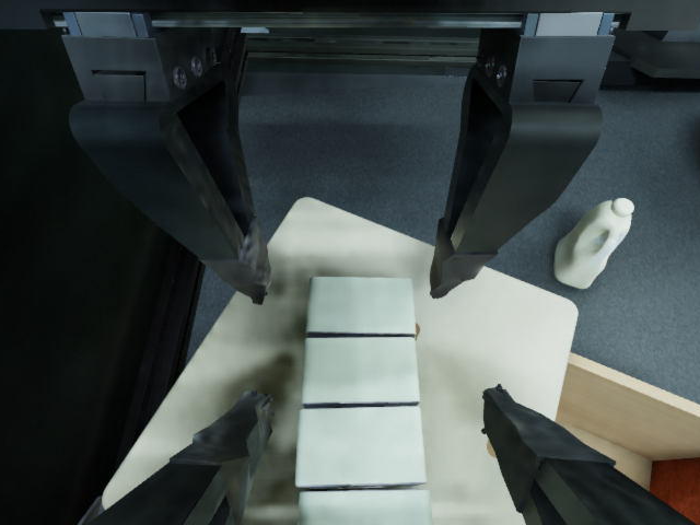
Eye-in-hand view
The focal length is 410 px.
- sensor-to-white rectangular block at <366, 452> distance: 4.7 inches
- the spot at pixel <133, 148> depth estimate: 3.7 inches
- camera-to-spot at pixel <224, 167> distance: 5.2 inches
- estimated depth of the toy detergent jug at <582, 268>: 11.0 inches
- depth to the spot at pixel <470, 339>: 6.8 inches
